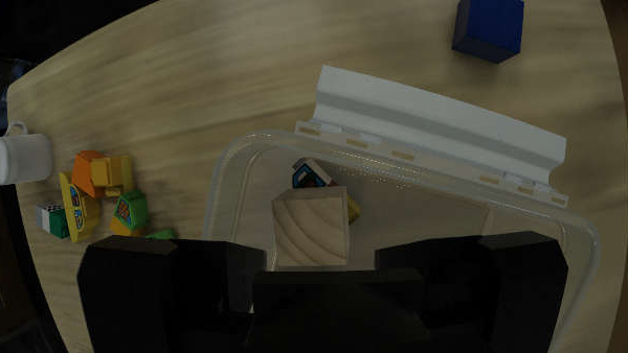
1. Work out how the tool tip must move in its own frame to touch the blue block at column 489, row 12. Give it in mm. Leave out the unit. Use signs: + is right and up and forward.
(+146, +183, +38)
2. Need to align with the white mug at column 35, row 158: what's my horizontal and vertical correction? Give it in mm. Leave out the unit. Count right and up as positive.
(-388, +58)
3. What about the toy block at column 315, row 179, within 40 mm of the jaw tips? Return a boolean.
false
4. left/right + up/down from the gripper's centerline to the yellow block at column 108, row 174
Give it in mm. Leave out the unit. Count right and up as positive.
(-225, +40)
